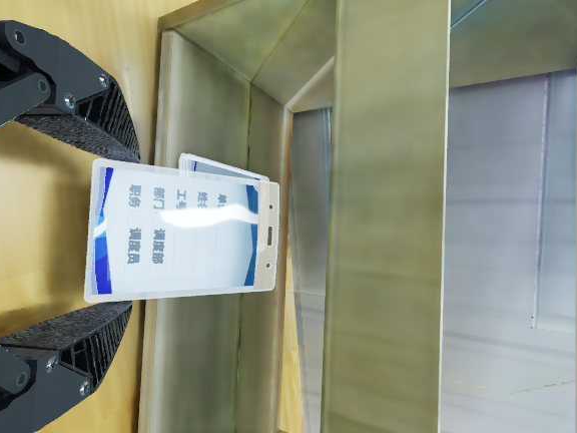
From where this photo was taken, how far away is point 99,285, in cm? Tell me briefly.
Seen from the camera, point 99,285 lies at a depth of 16.7 cm.

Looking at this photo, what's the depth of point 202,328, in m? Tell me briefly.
Measured from the camera, point 202,328 is 0.274 m away.

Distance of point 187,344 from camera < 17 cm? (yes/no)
no

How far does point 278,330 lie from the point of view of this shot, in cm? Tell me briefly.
Point 278,330 sits 38.9 cm from the camera.

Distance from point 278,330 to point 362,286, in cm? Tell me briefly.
From point 362,286 to point 278,330 it is 24.4 cm.

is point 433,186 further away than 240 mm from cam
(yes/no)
no

